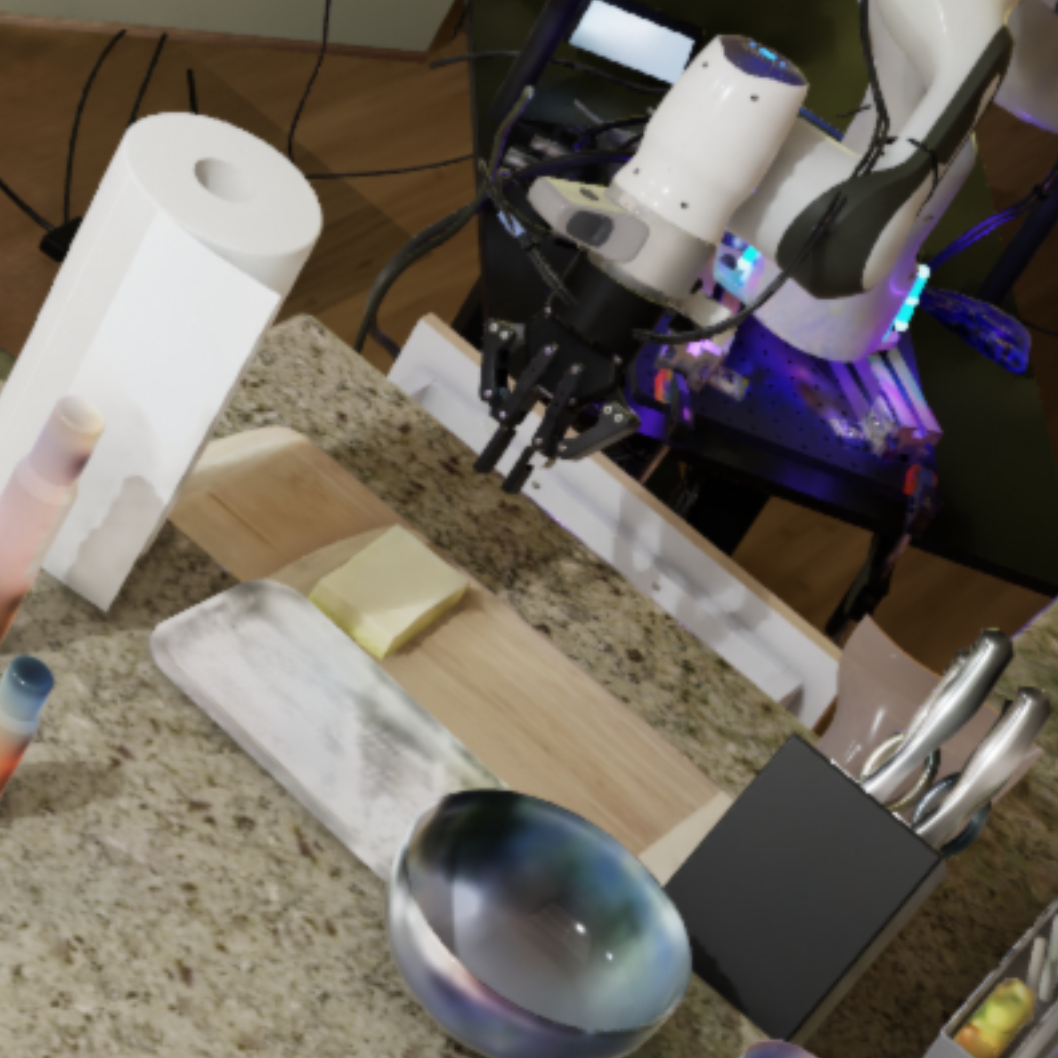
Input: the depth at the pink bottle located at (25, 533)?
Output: 2.34 meters
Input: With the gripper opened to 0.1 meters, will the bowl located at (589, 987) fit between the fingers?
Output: no
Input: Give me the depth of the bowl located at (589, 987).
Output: 2.41 meters
